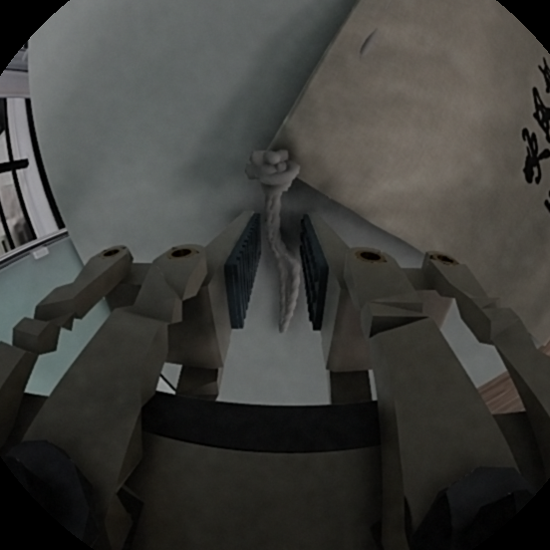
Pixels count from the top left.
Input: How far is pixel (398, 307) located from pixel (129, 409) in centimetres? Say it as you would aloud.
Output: three centimetres
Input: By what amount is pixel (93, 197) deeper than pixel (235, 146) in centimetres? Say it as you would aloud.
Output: two centimetres
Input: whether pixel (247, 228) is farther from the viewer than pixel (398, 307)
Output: yep
